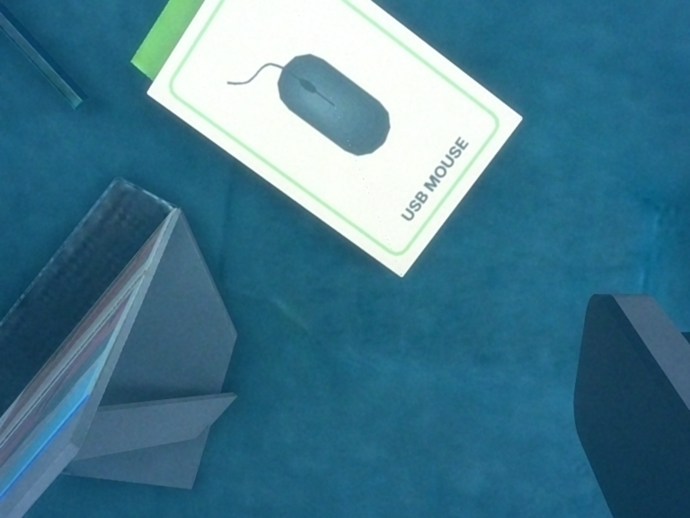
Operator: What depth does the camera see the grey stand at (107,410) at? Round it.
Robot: Roughly 12 inches
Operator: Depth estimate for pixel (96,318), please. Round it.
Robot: Roughly 12 inches
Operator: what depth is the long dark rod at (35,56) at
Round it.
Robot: Roughly 13 inches
